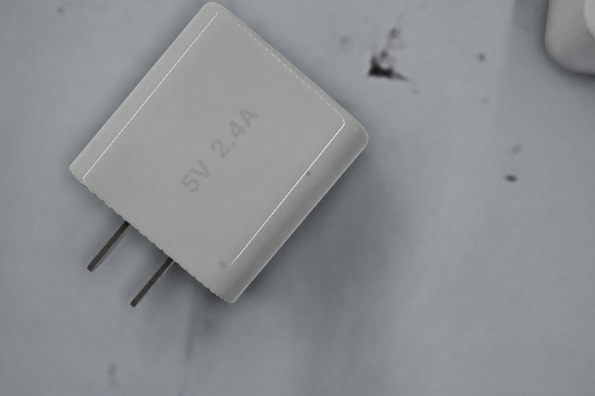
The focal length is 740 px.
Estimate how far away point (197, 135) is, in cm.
16.0
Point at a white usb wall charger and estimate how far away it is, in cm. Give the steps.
Location: (195, 179)
Endpoints: (119, 107), (282, 244)
Size in the image = sqrt((282 - 119)^2 + (244 - 107)^2) = 213 px
Actual size: about 4.7 cm
Distance = focal length * actual size / size in the image = 740 * 4.7 / 213 = 16.3 cm
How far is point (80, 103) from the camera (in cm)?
18.9
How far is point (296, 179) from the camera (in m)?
0.161
